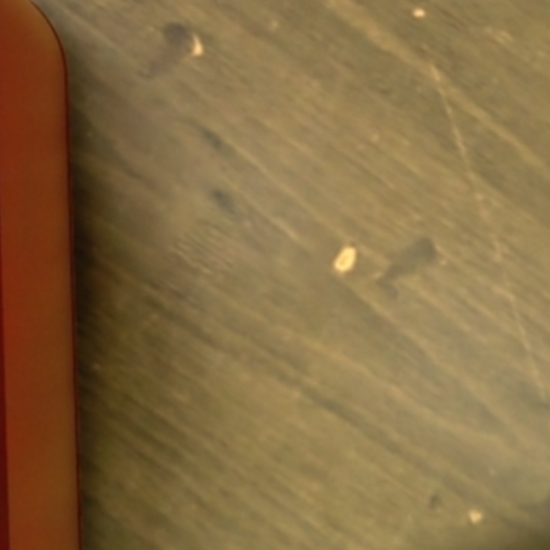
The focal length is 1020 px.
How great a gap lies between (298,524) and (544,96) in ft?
0.366

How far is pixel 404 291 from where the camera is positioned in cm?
23.0

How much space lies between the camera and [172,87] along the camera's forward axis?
23.3 cm

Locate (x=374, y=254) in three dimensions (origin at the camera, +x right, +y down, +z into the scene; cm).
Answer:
(2.3, -0.5, 23.0)

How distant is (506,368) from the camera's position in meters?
0.228

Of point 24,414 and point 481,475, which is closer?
point 24,414

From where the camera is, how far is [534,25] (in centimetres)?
23.0

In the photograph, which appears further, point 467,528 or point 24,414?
point 467,528

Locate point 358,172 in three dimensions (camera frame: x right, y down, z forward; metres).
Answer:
(0.019, -0.023, 0.231)

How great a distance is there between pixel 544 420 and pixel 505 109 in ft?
0.232

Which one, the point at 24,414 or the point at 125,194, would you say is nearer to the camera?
the point at 24,414

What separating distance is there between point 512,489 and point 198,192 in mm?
98

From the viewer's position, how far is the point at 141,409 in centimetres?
23.1

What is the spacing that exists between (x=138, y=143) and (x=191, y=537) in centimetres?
9.0

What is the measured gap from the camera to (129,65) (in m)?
0.234

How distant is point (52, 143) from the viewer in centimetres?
21.8

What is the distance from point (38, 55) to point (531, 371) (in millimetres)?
126

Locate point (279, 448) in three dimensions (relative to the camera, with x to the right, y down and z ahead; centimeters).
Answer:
(0.1, 3.9, 23.0)

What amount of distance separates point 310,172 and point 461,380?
58 millimetres

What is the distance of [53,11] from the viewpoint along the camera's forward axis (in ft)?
0.771

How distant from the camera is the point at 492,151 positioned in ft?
0.754
